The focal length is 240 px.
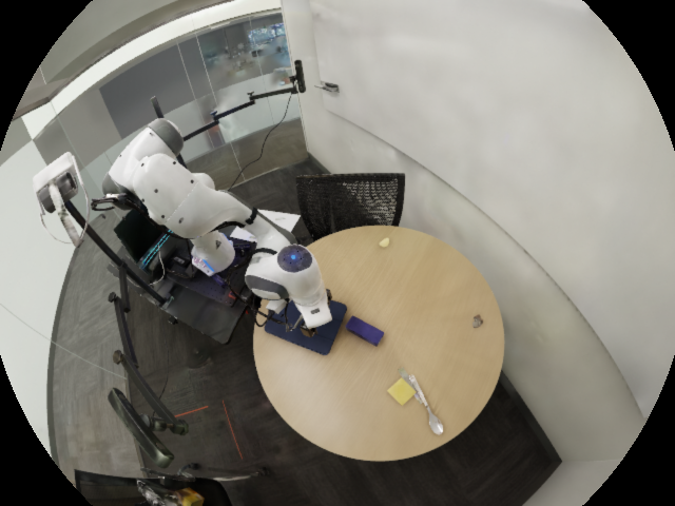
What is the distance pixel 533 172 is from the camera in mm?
592

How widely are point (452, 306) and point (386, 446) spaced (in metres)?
0.533

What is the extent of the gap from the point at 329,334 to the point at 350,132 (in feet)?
4.947

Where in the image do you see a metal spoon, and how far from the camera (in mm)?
[439, 427], 554 mm

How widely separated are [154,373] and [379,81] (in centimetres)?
251.8

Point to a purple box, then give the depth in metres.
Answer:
(357, 330), 0.763 metres

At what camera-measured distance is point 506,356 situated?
3.460ft

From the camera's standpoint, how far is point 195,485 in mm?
581

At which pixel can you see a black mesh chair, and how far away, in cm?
(304, 197), 105.7 cm

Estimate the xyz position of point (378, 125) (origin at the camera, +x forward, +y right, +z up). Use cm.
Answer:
(130.6, 24.3, 76.2)

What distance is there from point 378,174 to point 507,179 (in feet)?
1.751

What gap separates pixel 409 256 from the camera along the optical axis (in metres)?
0.958

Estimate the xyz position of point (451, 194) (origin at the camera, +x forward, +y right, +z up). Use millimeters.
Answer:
(1062, 553, 283)

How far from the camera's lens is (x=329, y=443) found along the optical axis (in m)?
0.568

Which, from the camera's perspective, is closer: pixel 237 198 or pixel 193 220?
pixel 193 220

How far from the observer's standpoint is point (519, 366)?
0.965 m

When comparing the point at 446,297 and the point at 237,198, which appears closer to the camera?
the point at 237,198

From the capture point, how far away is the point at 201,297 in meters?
0.893

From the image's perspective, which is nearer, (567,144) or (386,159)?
(567,144)

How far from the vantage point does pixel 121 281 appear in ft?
1.996
